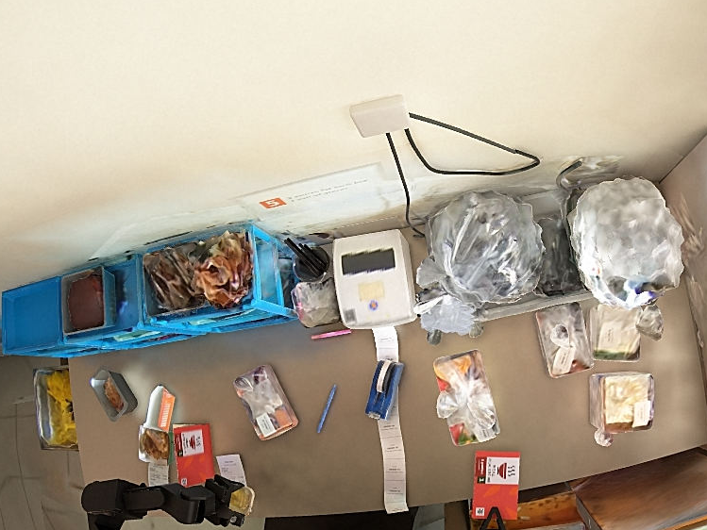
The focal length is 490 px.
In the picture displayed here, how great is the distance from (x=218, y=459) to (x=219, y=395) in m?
0.19

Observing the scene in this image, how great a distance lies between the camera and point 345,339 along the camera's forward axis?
1313mm

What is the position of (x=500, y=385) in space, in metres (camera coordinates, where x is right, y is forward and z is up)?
(0.372, 1.192, -0.307)

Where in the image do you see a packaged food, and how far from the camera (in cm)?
(559,350), 109.3 cm

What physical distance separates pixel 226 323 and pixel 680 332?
1.19 metres

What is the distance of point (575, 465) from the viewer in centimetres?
110.4

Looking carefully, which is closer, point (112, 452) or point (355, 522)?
point (112, 452)

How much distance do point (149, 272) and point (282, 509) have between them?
741mm

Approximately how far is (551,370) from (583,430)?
0.683ft

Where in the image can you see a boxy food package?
(618, 412)

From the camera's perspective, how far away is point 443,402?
107.0 cm

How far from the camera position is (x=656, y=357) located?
3.609 feet

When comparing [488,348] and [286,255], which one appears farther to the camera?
[286,255]

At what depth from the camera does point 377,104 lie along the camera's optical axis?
66.7 centimetres

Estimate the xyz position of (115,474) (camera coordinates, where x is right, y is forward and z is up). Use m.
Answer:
(-0.806, 1.420, -0.686)

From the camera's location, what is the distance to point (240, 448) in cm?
133.0

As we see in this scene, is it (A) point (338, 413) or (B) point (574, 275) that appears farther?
(A) point (338, 413)

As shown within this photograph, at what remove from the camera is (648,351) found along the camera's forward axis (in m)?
1.11

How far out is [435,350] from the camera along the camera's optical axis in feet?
4.10
